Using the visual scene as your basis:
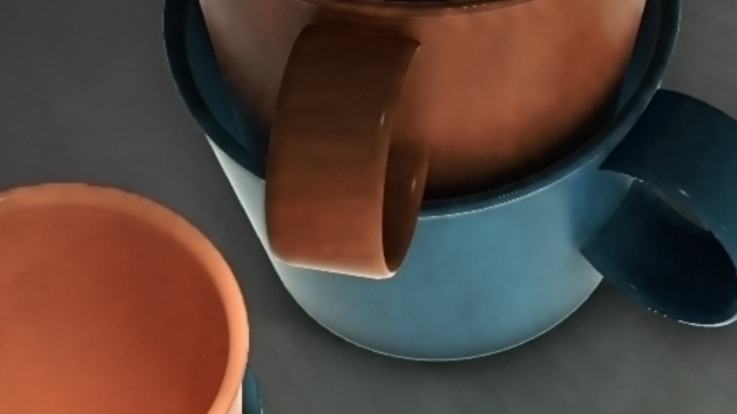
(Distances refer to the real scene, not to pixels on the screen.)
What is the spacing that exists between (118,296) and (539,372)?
0.073m

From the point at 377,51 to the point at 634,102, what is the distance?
39 millimetres

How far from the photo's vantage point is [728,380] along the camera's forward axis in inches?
22.30

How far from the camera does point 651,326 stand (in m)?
0.572

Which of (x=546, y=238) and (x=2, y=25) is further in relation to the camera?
(x=2, y=25)

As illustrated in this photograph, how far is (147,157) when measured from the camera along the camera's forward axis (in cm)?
59.2

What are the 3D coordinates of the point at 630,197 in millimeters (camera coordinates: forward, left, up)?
(562, -30, 1)

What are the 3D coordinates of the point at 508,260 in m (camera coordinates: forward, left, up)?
(0.549, -0.016, -0.006)

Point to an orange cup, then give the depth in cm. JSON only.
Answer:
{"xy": [50, 329], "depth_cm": 51.9}

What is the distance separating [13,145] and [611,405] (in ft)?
0.273

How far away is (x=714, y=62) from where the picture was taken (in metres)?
0.594

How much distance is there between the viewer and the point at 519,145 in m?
0.536

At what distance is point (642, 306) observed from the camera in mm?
573

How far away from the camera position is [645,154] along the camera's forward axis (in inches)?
21.22

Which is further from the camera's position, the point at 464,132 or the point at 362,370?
the point at 362,370

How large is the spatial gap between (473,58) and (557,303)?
0.055 metres

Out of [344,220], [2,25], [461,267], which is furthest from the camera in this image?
[2,25]

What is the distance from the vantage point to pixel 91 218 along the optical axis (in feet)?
1.657
